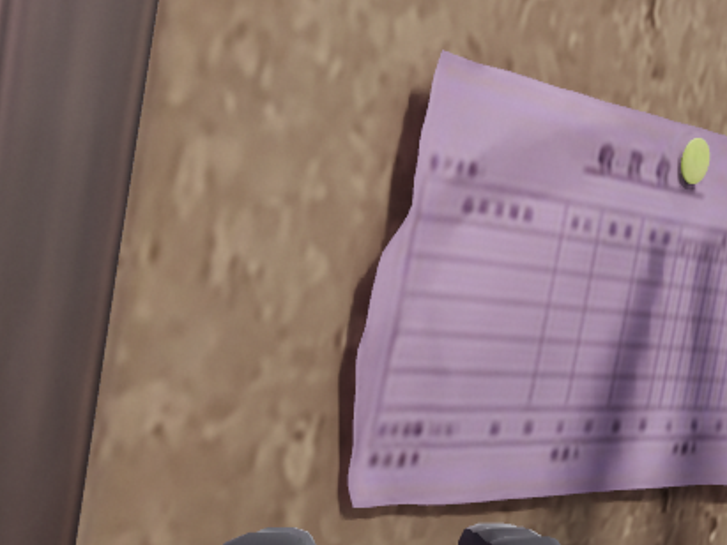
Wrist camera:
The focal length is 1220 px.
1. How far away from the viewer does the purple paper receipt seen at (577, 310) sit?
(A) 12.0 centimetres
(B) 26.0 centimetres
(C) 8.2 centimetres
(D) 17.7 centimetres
(B) 26.0 centimetres
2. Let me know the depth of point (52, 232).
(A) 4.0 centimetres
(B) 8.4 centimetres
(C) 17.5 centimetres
(C) 17.5 centimetres
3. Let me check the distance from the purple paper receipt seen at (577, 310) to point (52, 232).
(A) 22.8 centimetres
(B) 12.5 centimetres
(B) 12.5 centimetres
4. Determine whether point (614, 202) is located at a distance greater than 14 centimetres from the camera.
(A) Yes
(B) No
(A) Yes
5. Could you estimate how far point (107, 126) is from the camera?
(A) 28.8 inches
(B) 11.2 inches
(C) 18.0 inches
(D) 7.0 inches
(D) 7.0 inches
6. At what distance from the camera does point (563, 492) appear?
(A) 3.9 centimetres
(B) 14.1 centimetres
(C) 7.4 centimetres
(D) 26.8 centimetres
(D) 26.8 centimetres
